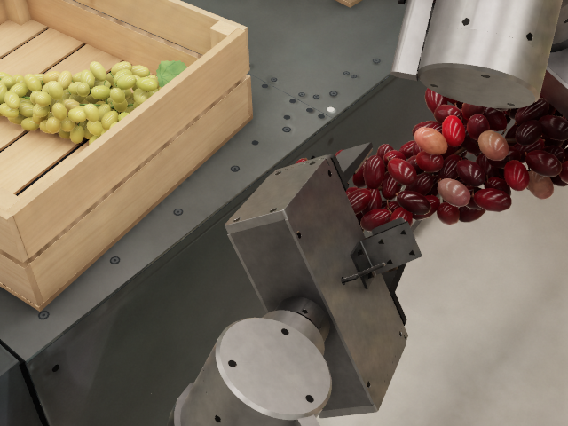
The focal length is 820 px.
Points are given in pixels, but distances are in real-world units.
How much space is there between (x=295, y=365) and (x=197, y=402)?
0.146 feet

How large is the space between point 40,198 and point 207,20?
0.338 metres

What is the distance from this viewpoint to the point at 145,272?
91.3 cm

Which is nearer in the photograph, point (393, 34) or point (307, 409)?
point (307, 409)

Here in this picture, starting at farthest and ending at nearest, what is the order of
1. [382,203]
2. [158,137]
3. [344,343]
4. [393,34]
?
[393,34] → [158,137] → [382,203] → [344,343]

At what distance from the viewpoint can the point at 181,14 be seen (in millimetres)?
1024

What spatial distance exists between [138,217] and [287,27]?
433 millimetres

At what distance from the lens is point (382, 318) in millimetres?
557

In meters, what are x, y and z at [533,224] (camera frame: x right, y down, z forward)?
(0.485, 0.023, 1.600)

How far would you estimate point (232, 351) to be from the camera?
345mm

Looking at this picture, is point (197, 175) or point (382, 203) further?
point (197, 175)

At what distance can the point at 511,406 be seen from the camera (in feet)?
4.344

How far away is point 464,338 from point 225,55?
712 mm

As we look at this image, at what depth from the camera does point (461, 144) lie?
62.0 cm

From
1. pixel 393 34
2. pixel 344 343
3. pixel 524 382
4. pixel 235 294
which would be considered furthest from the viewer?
pixel 524 382

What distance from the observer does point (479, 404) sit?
4.354ft

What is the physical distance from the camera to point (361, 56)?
1.181m

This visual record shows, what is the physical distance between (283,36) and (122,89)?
30.7 cm

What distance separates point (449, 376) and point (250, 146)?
22.49 inches

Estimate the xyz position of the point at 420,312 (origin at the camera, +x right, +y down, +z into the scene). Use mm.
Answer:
(240, 176, 1453)

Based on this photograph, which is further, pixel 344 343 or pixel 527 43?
pixel 344 343

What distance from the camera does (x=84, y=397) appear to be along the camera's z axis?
0.936m

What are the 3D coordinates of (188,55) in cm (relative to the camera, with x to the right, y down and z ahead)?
(-12.4, -20.4, 106.7)
